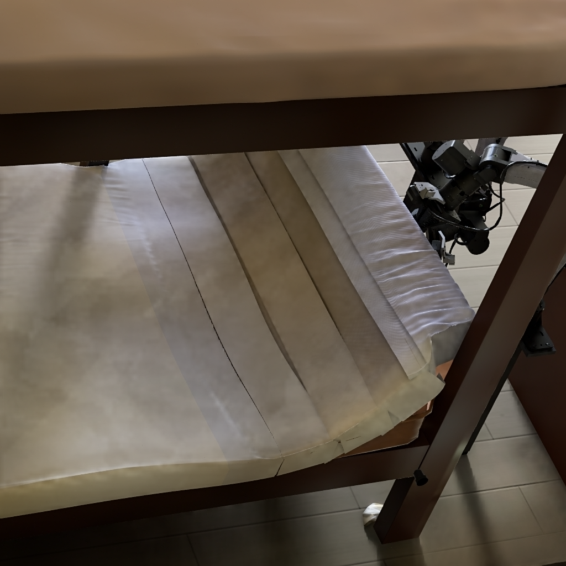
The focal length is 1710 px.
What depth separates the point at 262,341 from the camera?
12.974ft

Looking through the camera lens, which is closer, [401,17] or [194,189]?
[401,17]

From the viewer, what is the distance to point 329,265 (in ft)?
13.123

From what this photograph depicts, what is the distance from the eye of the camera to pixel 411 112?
10.108 ft

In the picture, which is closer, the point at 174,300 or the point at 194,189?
the point at 174,300

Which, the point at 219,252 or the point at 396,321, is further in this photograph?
the point at 219,252

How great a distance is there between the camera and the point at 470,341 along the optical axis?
3.754 metres

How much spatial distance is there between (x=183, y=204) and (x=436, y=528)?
1030mm

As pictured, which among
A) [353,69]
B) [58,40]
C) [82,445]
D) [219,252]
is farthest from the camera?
[219,252]

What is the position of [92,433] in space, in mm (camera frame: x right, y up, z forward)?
(-398, -313, 3581)

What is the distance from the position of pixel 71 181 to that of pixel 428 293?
926 millimetres

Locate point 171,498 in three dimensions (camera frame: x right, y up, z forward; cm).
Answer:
(-24.2, -46.8, 372.6)

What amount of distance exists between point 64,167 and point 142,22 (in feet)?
4.531

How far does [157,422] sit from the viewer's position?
3.665 m

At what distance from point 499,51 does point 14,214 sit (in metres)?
1.410

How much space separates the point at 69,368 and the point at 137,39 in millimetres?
1114

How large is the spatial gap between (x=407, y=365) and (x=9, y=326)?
2.862 feet

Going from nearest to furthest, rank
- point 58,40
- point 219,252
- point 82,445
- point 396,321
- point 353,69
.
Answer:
point 58,40 → point 353,69 → point 82,445 → point 396,321 → point 219,252

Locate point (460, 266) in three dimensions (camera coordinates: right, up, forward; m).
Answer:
(0.522, 0.050, 5.034)

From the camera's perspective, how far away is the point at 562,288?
176.03 inches

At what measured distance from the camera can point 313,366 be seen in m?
3.872

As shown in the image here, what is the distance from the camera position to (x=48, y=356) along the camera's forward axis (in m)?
3.712

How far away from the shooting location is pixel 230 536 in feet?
13.490
